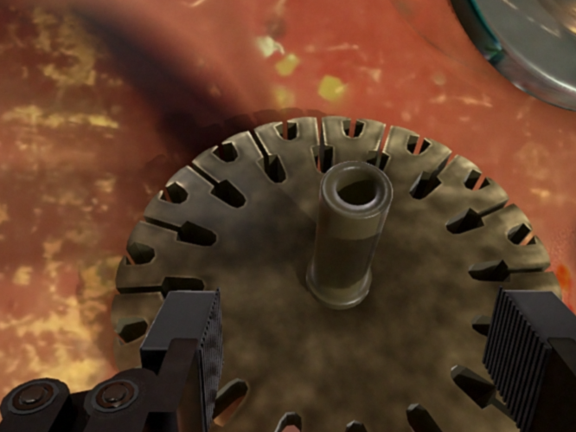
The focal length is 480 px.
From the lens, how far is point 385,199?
3.95 inches

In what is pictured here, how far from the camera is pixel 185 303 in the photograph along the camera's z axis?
79 mm

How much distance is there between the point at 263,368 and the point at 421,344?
0.143ft

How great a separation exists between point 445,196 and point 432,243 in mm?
19

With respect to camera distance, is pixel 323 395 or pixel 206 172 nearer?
pixel 323 395

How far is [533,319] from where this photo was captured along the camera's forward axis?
7.3cm

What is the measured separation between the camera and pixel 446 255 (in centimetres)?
14.5

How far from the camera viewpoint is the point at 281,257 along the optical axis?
14.5cm

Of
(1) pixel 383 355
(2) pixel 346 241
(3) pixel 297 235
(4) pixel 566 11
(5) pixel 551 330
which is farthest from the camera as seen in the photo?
(4) pixel 566 11

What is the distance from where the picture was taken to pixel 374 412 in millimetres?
121

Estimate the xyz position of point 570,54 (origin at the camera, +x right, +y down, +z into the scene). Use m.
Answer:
(0.133, -0.076, 0.224)

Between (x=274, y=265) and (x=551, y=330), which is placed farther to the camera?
(x=274, y=265)

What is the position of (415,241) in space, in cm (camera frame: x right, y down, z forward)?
(4.0, 0.8, 14.8)

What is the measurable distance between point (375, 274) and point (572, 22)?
0.174 m

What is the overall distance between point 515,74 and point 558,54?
0.021 m

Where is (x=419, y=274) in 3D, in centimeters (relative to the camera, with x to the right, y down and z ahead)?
(3.9, 1.8, 14.1)

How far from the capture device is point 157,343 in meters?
0.069

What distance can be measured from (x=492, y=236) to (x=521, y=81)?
11.6cm

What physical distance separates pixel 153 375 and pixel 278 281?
0.259ft

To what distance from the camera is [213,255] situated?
0.145 meters

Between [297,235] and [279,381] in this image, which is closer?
[279,381]

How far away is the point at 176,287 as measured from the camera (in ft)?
0.486

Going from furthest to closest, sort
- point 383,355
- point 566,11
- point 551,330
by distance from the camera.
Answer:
point 566,11
point 383,355
point 551,330
